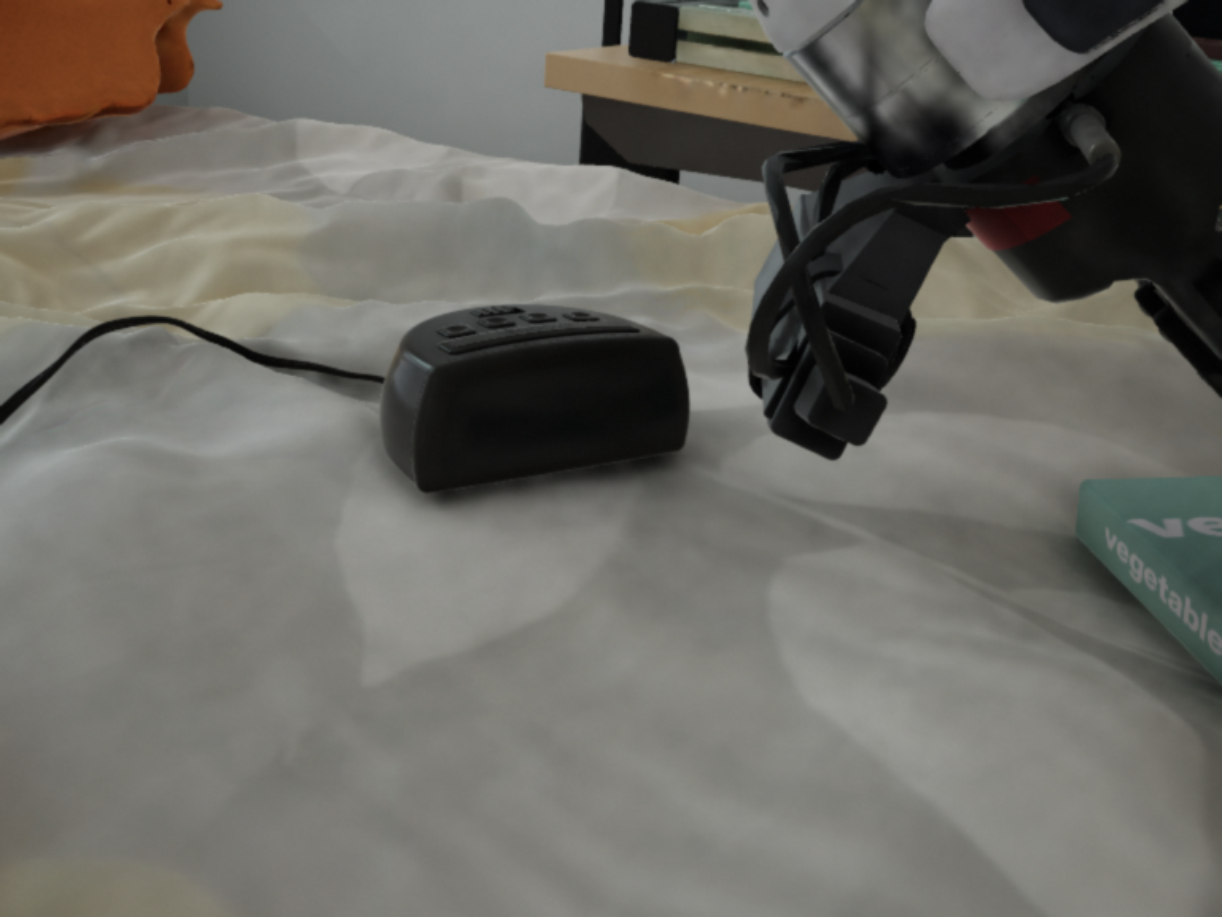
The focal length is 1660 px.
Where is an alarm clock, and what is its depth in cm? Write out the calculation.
Pixel: (629, 400)
Endpoints: (378, 412), (684, 363)
Size in the image = sqrt((684 - 378)^2 + (412 - 363)^2) = 310 px
True size: about 10.1 cm
Distance from the camera = focal length * true size / size in the image = 1660 * 10.1 / 310 = 54.1 cm
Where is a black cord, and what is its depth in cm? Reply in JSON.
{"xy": [40, 379], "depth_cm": 56.2}
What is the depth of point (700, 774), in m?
0.41
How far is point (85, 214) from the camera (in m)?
0.77
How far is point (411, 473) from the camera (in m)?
0.52
